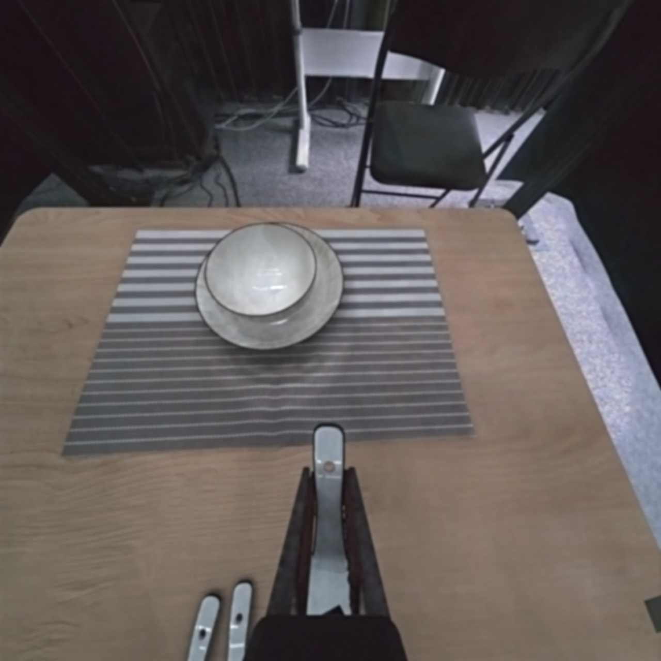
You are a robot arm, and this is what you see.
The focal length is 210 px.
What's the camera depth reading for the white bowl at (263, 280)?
roughly 275 mm
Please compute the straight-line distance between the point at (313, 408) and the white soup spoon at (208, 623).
roughly 189 mm
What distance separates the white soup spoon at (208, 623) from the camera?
roughly 176 mm
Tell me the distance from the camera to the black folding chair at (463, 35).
roughly 391 mm
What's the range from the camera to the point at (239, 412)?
roughly 239 mm
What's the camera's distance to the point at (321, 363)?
roughly 260 mm
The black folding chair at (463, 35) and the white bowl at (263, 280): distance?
roughly 601 mm
